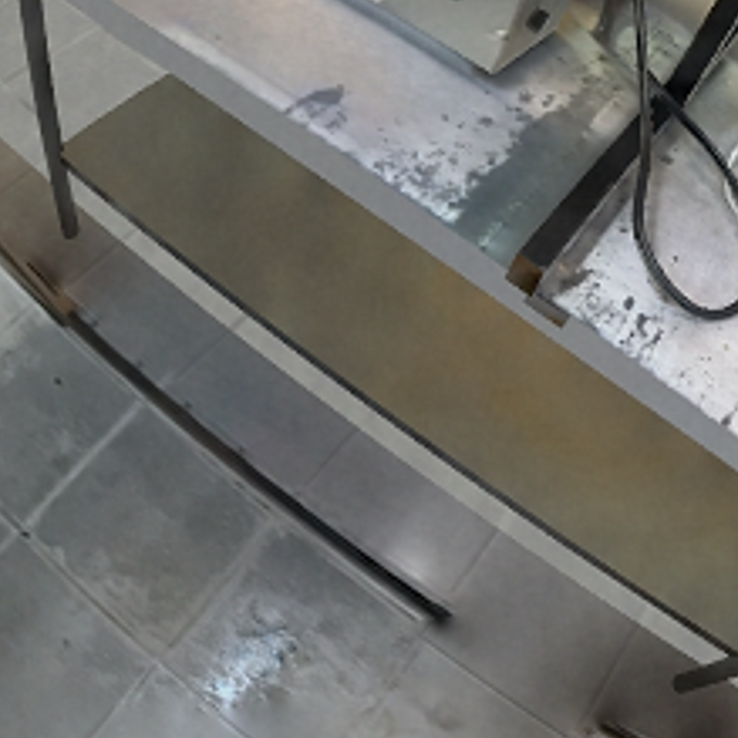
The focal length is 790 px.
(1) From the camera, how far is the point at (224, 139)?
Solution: 1.519 m
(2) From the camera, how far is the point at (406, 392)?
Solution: 1.300 m
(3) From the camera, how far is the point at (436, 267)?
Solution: 1.436 m
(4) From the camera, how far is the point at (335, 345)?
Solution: 1.325 m
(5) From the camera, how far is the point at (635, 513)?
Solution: 1.242 m
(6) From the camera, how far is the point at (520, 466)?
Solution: 1.260 m
